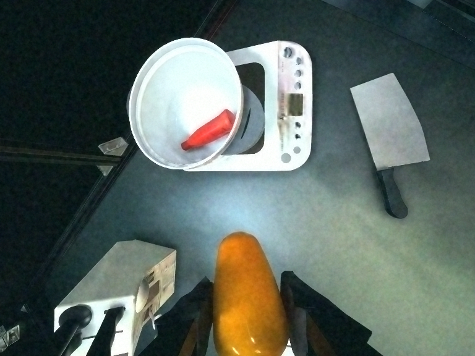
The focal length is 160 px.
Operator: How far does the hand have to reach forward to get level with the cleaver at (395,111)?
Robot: 10.0 cm.
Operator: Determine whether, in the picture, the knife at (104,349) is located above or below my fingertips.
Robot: Below.
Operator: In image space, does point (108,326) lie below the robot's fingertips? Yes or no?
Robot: Yes.
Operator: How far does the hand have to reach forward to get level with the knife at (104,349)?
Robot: 3.3 cm.
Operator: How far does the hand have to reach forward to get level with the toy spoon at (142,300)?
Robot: 8.4 cm.
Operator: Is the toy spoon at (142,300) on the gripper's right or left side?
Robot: Left.
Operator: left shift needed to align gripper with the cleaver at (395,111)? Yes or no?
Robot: No.
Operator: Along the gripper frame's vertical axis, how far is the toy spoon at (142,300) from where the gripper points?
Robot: Down: 7.9 cm.
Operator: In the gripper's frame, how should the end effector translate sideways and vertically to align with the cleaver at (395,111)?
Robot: Right: 17.5 cm and up: 12.9 cm.
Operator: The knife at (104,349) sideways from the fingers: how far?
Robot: Left: 10.6 cm.
